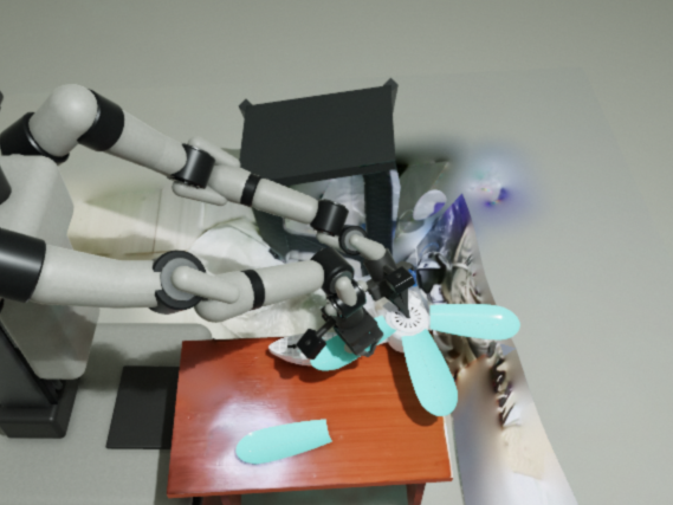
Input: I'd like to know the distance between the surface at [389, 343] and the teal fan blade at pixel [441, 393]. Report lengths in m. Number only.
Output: 0.19
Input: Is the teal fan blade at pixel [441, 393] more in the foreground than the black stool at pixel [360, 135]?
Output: yes
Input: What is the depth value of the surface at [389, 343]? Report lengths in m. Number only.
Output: 1.49
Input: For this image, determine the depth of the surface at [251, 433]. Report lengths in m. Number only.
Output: 1.38
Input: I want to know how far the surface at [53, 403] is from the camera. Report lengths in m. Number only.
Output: 1.47
